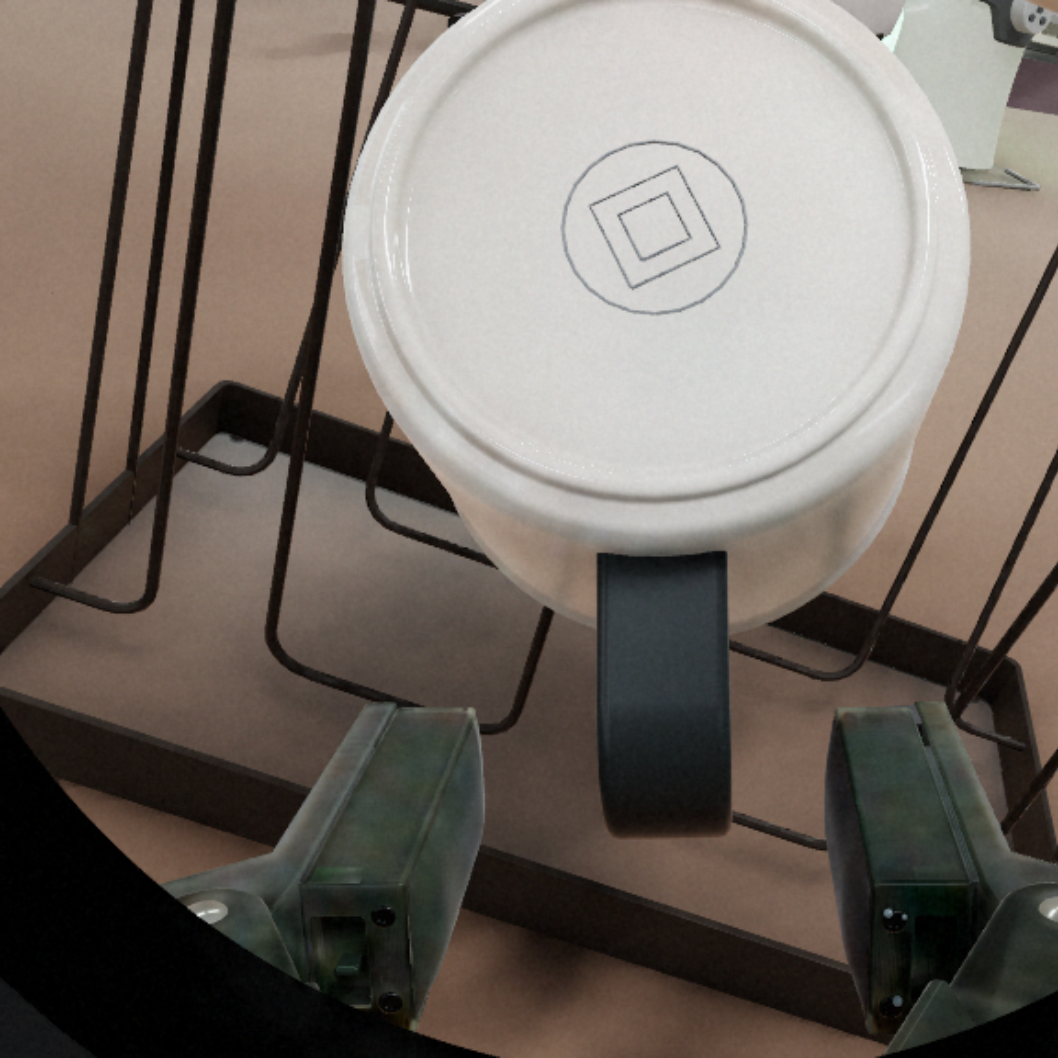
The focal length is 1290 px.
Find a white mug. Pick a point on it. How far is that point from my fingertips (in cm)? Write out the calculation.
Where the fingertips would meet: at (657, 750), depth ≈ 18.9 cm
White mug: at (754, 357), depth ≈ 16.5 cm
Ahead = object depth - fingertip depth = 16.5 - 18.9 = -2.4 cm
Right of the fingertips ≈ 1.3 cm
Down from the fingertips ≈ -5.4 cm
Distance = sqrt(ahead^2 + right^2 + down^2) = sqrt((-2.4)^2 + 1.3^2 + (-5.4)^2) = 6.1 cm
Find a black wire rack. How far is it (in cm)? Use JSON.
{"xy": [162, 640], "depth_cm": 27.0}
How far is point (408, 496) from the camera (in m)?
0.344
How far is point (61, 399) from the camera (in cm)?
33.0
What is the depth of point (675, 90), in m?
0.172
